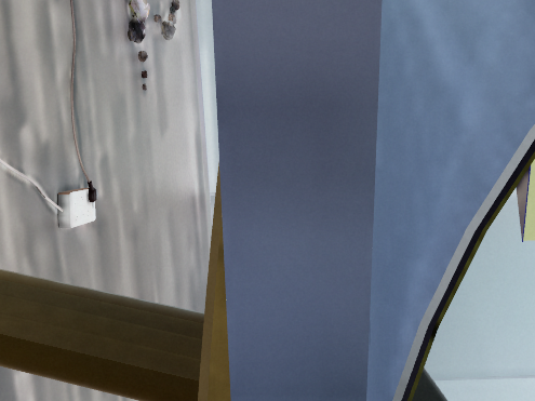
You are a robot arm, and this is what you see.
The side-to-side move that centers the gripper on the point at x=36, y=282 is 0.133 m left.
The point at x=36, y=282 appears at a camera distance of 0.397 m.
For alignment with the point at x=222, y=364, the direction of travel is left.
From the lens, the point at x=222, y=364 is about 0.154 m away.
